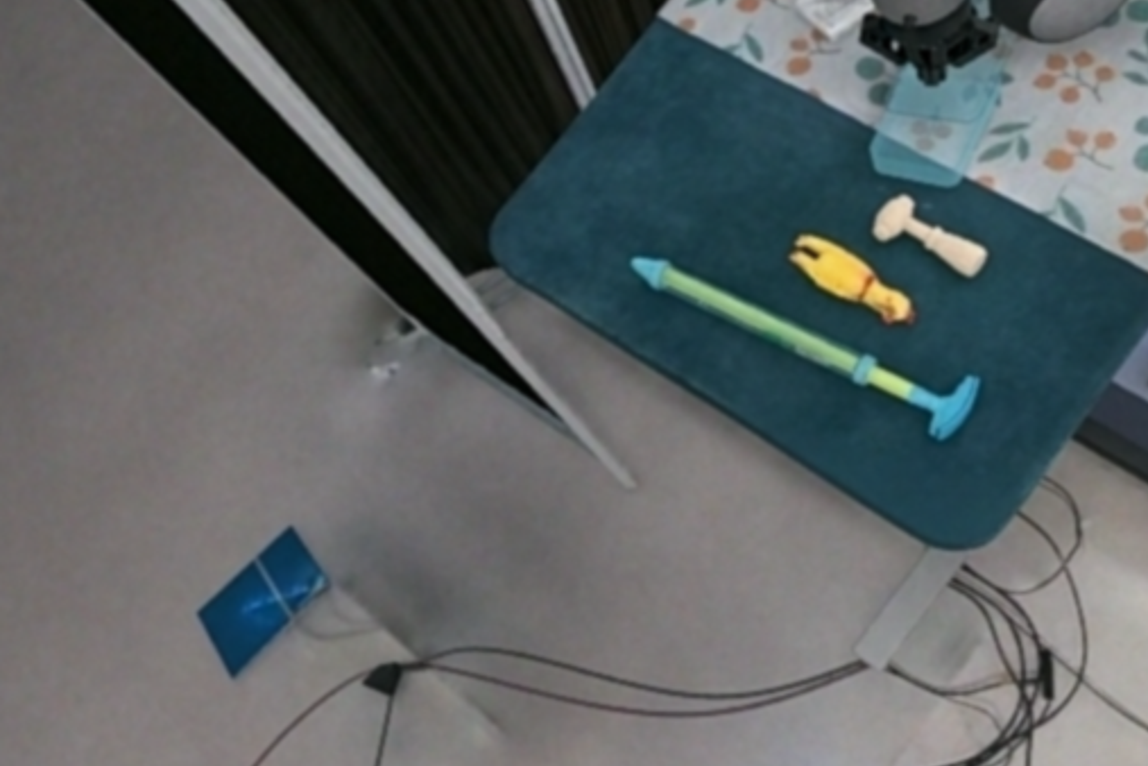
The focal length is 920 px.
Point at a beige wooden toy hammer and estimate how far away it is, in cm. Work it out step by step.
Position in the image: (958, 248)
Endpoints: (881, 213), (985, 255)
Span in the image = sqrt((985 - 881)^2 + (255 - 213)^2) = 112 px
Physical span: about 12.0 cm
Depth = focal length * physical span / span in the image = 920 * 12.0 / 112 = 98.6 cm
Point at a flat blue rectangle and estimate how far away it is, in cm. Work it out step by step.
Position in the image: (266, 613)
Endpoints: (215, 648), (309, 553)
Span in the image = sqrt((309 - 215)^2 + (648 - 553)^2) = 134 px
Physical span: about 26.5 cm
Depth = focal length * physical span / span in the image = 920 * 26.5 / 134 = 181.9 cm
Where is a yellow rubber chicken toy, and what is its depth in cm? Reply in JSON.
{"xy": [850, 279], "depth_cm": 96.4}
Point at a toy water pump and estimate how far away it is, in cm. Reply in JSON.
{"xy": [682, 282], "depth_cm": 101.9}
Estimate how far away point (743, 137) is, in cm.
109.2
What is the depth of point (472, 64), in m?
1.417
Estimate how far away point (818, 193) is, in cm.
104.6
